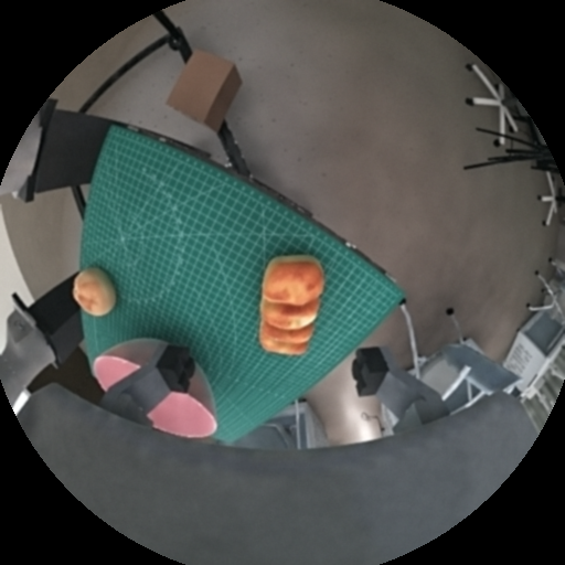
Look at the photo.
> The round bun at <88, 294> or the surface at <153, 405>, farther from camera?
The round bun at <88, 294>.
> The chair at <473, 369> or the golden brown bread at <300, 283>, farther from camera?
The chair.
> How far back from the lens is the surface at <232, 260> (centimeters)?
22.2 centimeters.
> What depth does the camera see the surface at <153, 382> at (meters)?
0.068 meters.
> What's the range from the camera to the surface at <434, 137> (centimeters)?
71.0 centimeters.
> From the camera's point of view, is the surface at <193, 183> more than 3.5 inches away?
Yes.
